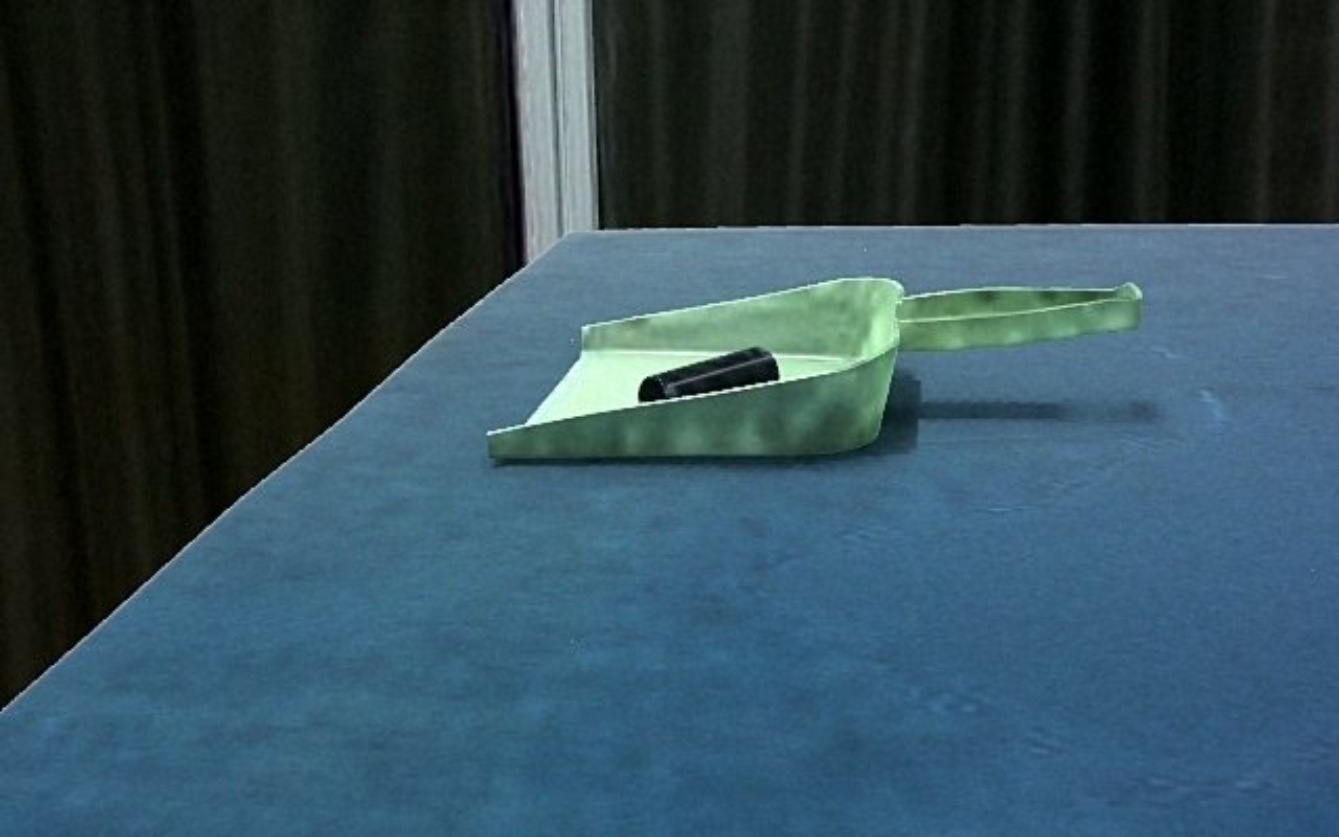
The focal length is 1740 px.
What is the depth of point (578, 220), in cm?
105.5
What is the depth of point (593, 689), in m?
0.336
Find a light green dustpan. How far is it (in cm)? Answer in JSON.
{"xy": [833, 404], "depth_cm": 46.6}
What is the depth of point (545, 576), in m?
0.395
